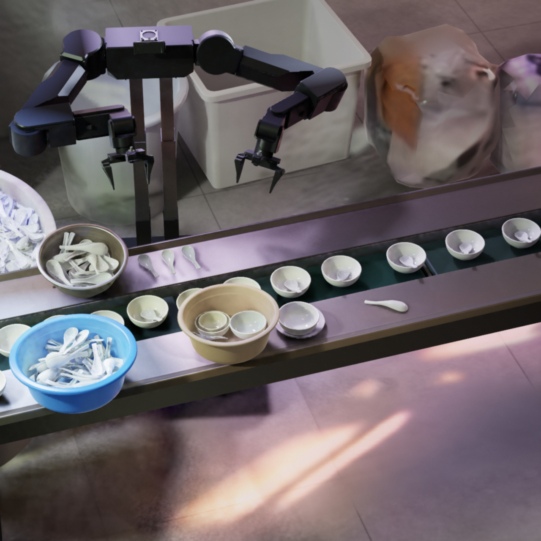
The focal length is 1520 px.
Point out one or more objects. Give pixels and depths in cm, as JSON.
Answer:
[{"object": "white bowl", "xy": [245, 321], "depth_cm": 423.6}]

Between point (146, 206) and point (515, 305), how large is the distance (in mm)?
1375

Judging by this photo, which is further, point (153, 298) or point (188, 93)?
point (188, 93)

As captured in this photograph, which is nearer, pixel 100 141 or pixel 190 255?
pixel 190 255

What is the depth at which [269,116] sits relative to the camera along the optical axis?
14.649 feet

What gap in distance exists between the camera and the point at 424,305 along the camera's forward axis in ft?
14.226

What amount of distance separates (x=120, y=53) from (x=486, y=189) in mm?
1205

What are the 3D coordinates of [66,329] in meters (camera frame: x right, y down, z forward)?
(-0.550, 0.159, 4.111)

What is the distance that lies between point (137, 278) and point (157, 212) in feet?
5.578

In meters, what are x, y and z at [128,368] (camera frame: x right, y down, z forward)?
(-0.367, 0.253, 3.932)

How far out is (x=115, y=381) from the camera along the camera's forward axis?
3.951 meters

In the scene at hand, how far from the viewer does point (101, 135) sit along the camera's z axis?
440.1 cm

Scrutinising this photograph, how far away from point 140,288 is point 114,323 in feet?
0.996

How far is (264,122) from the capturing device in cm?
444.1

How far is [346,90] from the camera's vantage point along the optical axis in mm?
6113

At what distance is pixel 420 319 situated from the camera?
14.027 ft

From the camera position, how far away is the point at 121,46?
14.849 feet

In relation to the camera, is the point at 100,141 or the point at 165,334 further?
the point at 100,141
